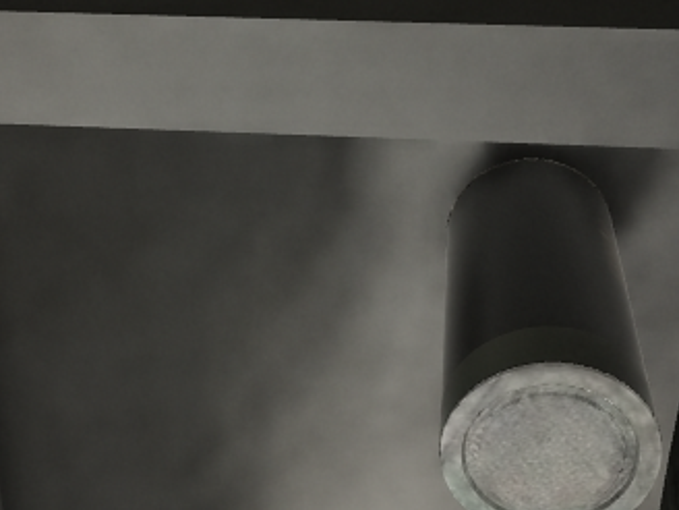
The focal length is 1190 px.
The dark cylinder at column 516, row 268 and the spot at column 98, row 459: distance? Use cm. 16.1
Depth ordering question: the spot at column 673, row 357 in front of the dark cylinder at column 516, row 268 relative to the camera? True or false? false
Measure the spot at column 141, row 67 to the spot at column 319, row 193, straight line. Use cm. 14.0
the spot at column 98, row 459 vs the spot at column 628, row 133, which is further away spot at column 98, row 459
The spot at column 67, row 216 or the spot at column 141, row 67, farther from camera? spot at column 67, row 216
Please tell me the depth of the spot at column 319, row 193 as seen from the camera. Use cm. 29.9
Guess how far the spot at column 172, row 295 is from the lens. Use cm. 31.7
